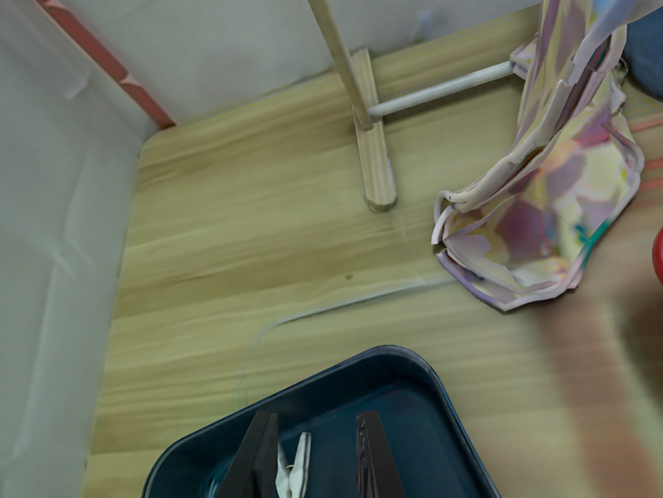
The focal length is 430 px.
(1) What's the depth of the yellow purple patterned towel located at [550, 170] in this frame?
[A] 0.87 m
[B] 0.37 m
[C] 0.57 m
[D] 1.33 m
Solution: B
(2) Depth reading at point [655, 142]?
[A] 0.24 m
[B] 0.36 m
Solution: B
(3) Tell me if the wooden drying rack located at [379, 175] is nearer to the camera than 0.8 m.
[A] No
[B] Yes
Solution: B
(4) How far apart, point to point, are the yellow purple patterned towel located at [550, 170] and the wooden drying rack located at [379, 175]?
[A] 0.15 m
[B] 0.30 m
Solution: A
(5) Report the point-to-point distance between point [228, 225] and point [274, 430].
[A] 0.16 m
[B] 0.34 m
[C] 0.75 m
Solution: B
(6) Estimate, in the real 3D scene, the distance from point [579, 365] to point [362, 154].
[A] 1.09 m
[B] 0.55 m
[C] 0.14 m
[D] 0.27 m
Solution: D
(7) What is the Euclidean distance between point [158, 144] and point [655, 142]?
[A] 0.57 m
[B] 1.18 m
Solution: A
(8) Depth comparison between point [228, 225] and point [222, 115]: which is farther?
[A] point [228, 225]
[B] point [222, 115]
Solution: B
